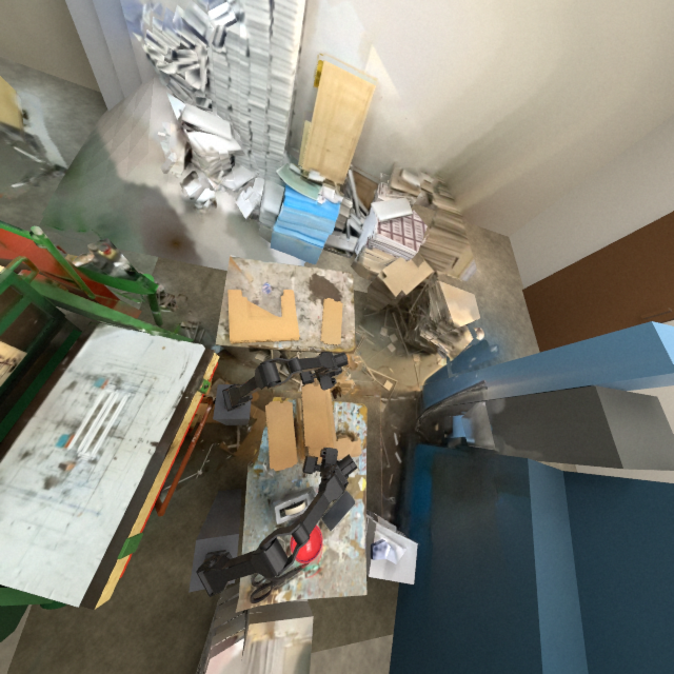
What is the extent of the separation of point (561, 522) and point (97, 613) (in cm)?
239.5

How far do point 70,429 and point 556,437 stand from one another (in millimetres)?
2169

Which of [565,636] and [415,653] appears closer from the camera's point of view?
[565,636]

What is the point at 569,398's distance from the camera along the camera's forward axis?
125.5 centimetres

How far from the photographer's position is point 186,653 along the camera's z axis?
133.6 centimetres

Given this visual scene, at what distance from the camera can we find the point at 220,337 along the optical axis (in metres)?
1.28

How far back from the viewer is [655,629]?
91.9cm

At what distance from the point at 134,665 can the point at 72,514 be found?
1.16 m

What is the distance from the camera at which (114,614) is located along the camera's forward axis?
130.0cm

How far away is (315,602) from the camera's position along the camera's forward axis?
62.37 inches

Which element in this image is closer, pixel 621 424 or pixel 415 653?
pixel 621 424

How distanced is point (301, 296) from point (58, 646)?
210.2cm

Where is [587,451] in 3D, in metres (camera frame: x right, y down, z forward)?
(1.158, 0.529, 1.156)

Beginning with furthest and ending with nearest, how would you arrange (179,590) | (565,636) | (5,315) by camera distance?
(179,590) → (565,636) → (5,315)

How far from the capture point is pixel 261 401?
188.9cm

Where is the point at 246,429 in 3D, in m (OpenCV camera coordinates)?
(-0.647, 0.662, 1.794)

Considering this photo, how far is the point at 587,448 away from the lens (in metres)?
1.16
